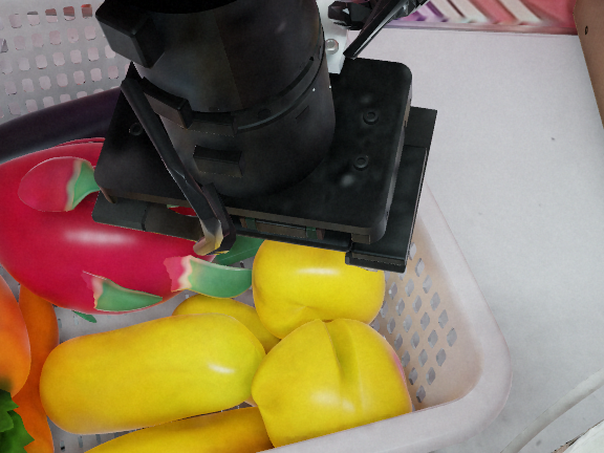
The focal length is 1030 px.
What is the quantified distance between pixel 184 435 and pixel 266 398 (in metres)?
0.042

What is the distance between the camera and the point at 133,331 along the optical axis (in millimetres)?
482

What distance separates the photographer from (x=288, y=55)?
28.5 centimetres

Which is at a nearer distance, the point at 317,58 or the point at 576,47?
the point at 317,58

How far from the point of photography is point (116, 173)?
13.98 inches

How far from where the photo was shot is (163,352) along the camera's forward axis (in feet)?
1.518

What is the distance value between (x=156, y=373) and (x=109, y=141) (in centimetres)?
14.1

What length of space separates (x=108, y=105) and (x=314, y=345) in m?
0.232

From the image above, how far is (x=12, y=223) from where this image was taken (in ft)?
1.649

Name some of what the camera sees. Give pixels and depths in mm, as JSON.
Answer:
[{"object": "yellow elongated food", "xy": [221, 374], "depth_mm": 454}]

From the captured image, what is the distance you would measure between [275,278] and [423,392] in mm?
117

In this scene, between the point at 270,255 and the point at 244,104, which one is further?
the point at 270,255

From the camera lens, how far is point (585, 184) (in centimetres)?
66.0

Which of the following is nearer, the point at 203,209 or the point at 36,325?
the point at 203,209

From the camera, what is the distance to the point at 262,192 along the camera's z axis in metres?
0.343

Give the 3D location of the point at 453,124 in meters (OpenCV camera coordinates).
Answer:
(0.102, -0.069, 0.693)

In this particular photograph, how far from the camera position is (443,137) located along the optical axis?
2.243ft

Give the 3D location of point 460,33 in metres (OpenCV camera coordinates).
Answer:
(0.118, -0.144, 0.762)
